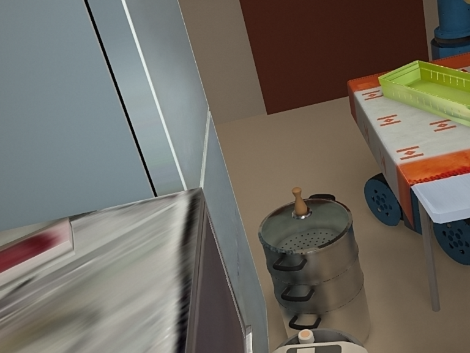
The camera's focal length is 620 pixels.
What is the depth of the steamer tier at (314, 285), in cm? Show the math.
Actual size ~ 24.8 cm
Edge pixels: (275, 294), (362, 275)
Size in pixels = sqrt((362 - 275)**2 + (294 - 275)**2) = 89 px
Depth = focal length * actual size / size in pixels = 620 * 24.8 / 89 = 172.8 cm
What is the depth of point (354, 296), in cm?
167.7
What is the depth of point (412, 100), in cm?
130.8
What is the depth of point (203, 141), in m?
1.43
